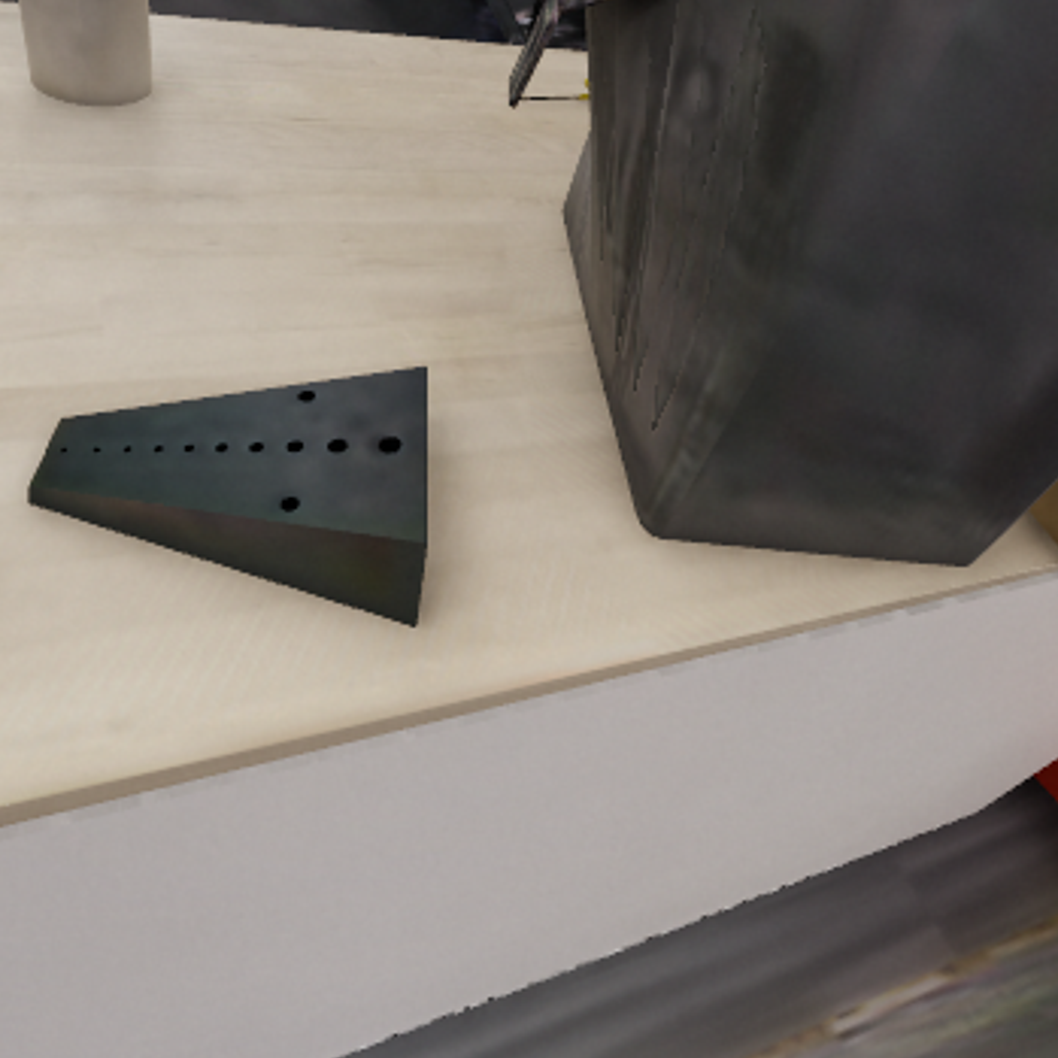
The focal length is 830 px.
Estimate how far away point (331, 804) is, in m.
0.40
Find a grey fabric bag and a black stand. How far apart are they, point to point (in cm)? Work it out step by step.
Grey fabric bag: at (929, 328), depth ~ 37.3 cm
Black stand: at (247, 471), depth ~ 40.6 cm
Difference in the image plane ~ 32.3 cm
Depth difference = 40.6 - 37.3 = 3.3 cm
Straight-line distance = sqrt(difference in the image plane**2 + depth difference**2) = sqrt(32.3**2 + 3.3**2) = 32.5 cm
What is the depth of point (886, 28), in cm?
28.9
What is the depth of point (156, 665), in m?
0.36
